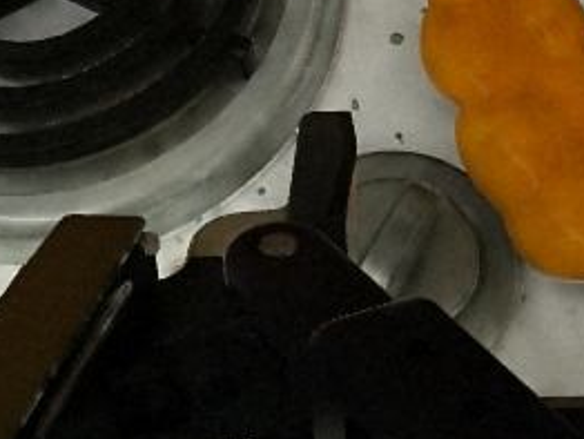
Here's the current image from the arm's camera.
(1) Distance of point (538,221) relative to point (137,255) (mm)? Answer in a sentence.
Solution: The vector from point (137,255) to point (538,221) has a length of 120 mm.
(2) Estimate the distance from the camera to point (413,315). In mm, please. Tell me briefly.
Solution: Point (413,315) appears at a camera distance of 99 mm.
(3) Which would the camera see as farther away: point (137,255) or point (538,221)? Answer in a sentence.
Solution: Checking point (137,255) against point (538,221), the farther from the camera turns out to be point (538,221).
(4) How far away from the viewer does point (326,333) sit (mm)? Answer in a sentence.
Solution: Seen from the camera, point (326,333) lies at a depth of 98 mm.
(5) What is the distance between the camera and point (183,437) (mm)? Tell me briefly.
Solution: Point (183,437) appears at a camera distance of 121 mm.
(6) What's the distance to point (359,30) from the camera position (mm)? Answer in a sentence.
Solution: The estimated depth of point (359,30) from the camera is 261 mm.
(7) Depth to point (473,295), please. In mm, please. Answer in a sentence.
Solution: The distance between the camera and point (473,295) comes out to 229 mm.
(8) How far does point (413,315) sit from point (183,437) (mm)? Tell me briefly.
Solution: Point (183,437) and point (413,315) are 35 mm apart.
